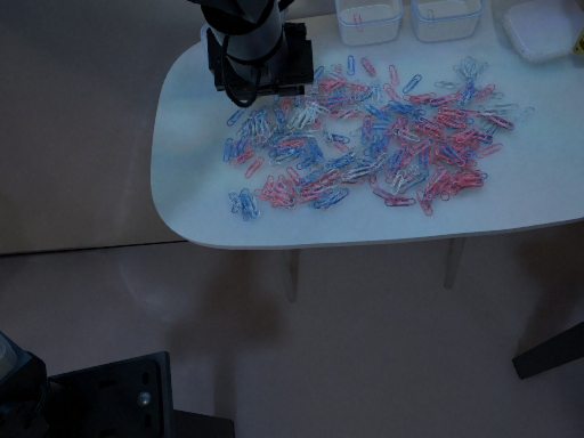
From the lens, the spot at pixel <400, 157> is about 49 cm away.
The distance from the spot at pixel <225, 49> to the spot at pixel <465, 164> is 27 cm.
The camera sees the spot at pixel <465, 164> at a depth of 48 cm.
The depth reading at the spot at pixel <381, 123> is 52 cm.
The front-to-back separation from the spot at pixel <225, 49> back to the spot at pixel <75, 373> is 7 cm.
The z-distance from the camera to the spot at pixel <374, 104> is 53 cm.
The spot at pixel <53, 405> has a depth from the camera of 37 cm.
